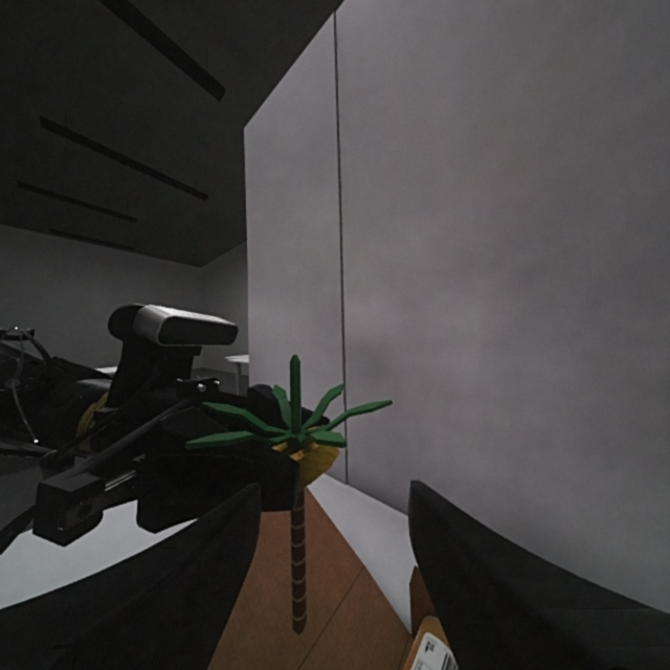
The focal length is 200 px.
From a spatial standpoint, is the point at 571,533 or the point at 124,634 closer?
the point at 124,634

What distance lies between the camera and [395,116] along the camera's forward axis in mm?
372

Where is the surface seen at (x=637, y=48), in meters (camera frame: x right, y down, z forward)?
(0.308, -0.292, 0.208)

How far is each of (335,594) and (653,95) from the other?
61.6cm

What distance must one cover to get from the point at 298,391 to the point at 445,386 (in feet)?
0.929

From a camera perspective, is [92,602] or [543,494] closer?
[92,602]

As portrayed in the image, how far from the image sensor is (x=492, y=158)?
0.284 metres

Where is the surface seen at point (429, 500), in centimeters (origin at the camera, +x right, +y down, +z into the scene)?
(3.1, 5.5, 6.8)

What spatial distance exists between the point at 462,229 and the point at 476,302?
112 mm

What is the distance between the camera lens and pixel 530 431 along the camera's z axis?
0.266 meters

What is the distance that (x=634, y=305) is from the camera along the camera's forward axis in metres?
0.213

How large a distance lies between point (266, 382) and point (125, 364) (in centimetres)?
52.4

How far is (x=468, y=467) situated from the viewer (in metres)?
0.310

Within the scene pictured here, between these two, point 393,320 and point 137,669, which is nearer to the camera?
point 137,669

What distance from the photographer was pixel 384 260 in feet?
1.278

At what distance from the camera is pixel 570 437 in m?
0.245

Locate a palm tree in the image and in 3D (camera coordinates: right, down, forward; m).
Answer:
(326, 437), at (-0.004, 0.045, 0.090)

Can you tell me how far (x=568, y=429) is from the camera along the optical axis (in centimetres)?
24.5
